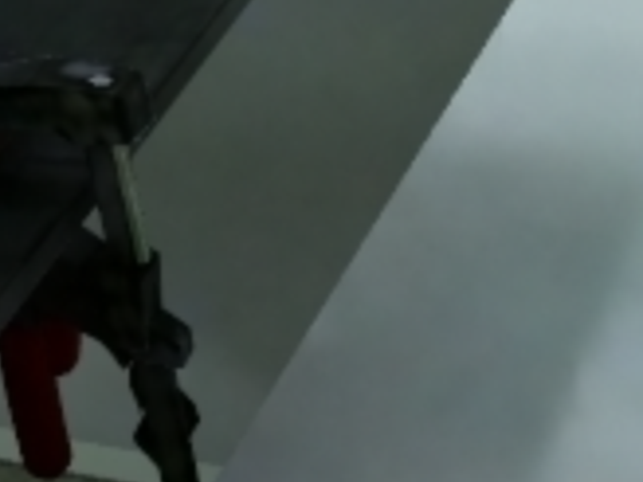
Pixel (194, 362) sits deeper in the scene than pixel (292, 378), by 0.834 m.
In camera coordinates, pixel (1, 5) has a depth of 0.960 m.
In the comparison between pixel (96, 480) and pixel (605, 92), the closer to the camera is pixel (605, 92).
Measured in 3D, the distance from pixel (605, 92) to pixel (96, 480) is 0.889 m.
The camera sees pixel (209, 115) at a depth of 1.582 m.
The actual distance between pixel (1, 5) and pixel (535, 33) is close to 0.274 m.
